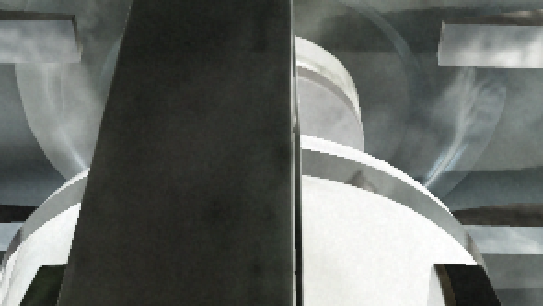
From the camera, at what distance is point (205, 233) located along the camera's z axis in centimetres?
9.2

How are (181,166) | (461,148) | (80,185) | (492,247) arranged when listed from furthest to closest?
(461,148), (492,247), (80,185), (181,166)

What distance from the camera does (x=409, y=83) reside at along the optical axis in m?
0.234

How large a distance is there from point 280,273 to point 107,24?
0.467ft

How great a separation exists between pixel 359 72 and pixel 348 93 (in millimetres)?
10

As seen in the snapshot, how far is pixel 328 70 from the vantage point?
220 millimetres

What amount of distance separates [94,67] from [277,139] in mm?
132

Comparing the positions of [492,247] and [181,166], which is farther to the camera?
[492,247]

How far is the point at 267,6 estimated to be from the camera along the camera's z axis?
0.423 ft

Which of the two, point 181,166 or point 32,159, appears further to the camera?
point 32,159

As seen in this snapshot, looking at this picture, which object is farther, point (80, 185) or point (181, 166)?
point (80, 185)

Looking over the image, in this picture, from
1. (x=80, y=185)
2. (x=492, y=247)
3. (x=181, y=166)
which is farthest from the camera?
(x=492, y=247)

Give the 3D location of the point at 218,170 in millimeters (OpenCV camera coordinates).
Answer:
(-7, 2, 100)

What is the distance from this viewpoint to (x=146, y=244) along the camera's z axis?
9.1 cm

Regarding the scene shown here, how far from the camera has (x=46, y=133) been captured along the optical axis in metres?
0.254

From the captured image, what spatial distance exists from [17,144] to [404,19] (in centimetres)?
12.6

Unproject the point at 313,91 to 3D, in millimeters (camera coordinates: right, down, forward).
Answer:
(11, -16, 214)

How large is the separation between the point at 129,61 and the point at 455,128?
0.473ft

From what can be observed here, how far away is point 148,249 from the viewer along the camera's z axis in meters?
0.091

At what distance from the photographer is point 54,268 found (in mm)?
106

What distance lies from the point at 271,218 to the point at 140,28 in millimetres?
45

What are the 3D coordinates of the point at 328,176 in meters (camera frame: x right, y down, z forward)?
(0.011, 0.005, 0.162)

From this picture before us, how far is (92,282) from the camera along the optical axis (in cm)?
8.8
